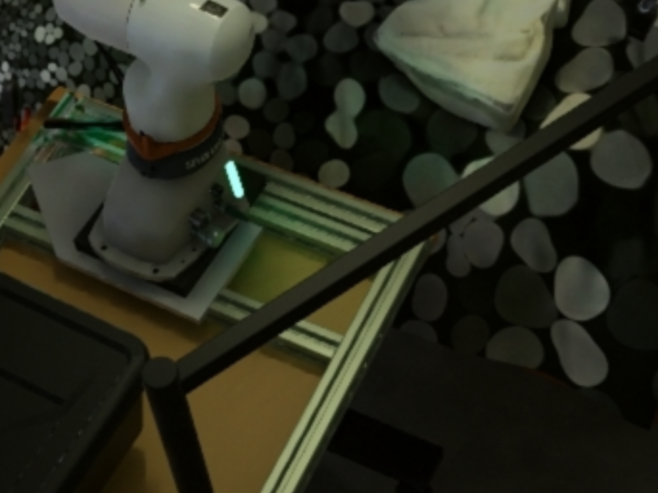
distance from camera to point x=292, y=359	2.17m.
farther of point x=497, y=327 and point x=346, y=422	Point x=346, y=422.
depth at point x=639, y=206	2.24m.
point x=551, y=225 depth (from camera)	2.29m.
point x=292, y=359 / point x=639, y=206 distance	0.50m.
